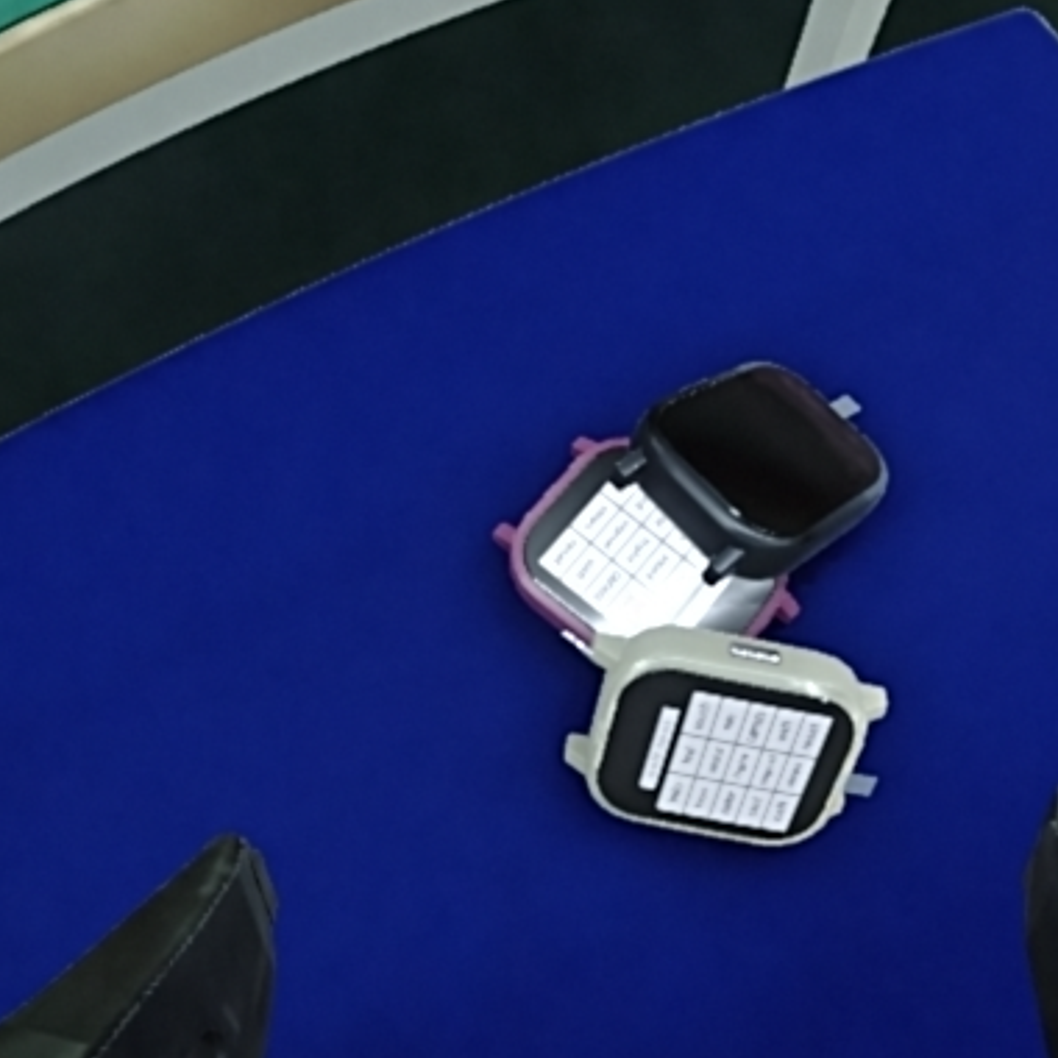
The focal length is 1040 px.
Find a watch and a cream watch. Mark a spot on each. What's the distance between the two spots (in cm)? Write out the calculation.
Watch: pixel (728, 444), depth: about 19.7 cm
Cream watch: pixel (714, 767), depth: about 17.9 cm
Gap across the image: about 5.7 cm
Depth gap = 19.7 - 17.9 = 1.8 cm
Total distance = sqrt(gap across the image^2 + depth gap^2) = sqrt(5.7^2 + 1.8^2) = 6.0 cm
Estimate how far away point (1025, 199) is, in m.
0.269
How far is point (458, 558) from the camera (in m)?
0.212
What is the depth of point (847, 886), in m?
0.193
